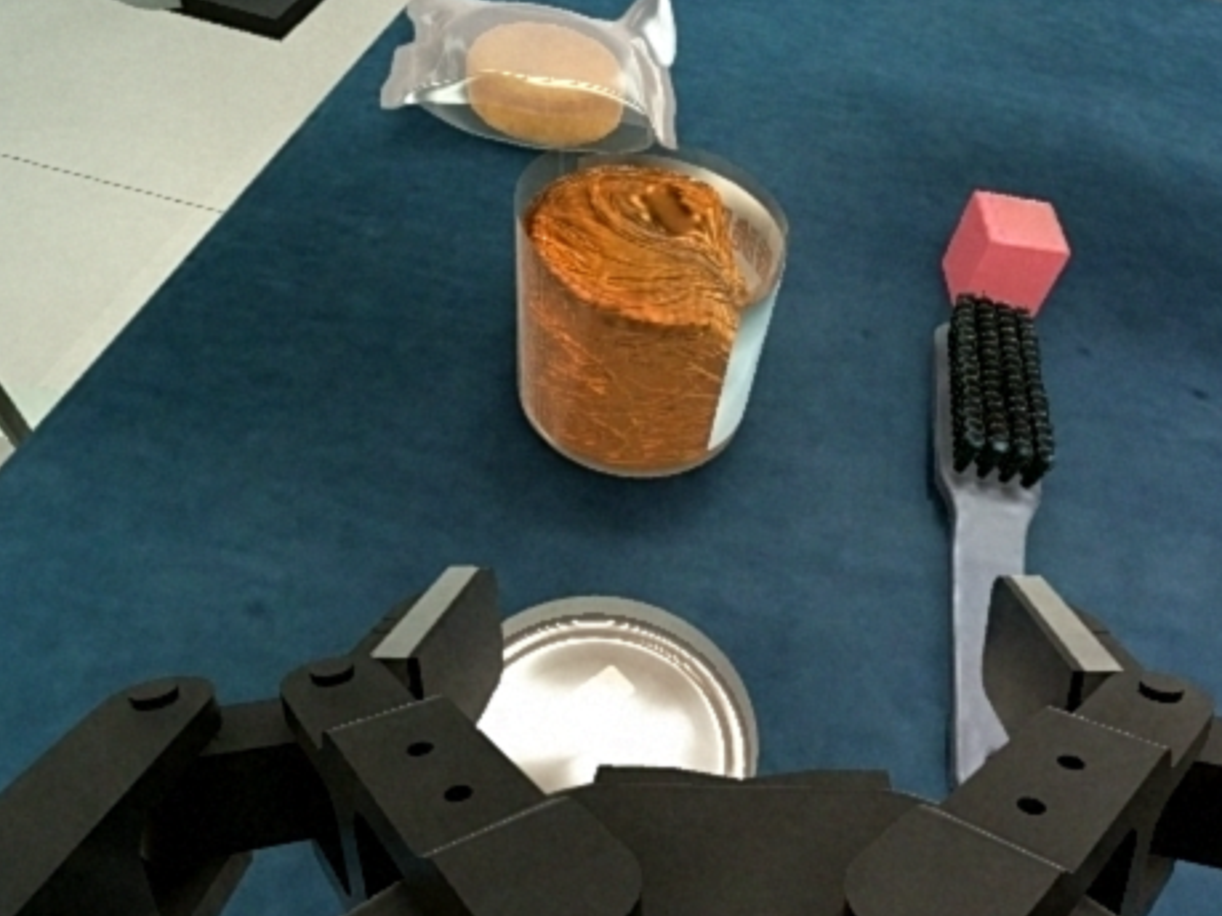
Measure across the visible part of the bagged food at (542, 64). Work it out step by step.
Actual size: about 12.9 cm
Edges: (391, 68), (673, 62)
Size in pixels = sqrt((673 - 391)^2 + (68 - 62)^2) = 282 px
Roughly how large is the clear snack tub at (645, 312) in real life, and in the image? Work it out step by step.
Actual size: about 10.7 cm
Edges: (652, 136), (652, 476)
Size in pixels = 476 - 136 = 340 px
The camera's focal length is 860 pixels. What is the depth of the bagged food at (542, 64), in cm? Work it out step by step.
Depth = focal length * actual size / size in pixels = 860 * 12.9 / 282 = 39.3 cm
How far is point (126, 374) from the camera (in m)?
0.274
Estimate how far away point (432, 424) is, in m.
0.286
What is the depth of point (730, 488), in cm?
29.4
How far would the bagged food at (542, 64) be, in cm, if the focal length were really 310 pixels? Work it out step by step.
Depth = focal length * actual size / size in pixels = 310 * 12.9 / 282 = 14.2 cm
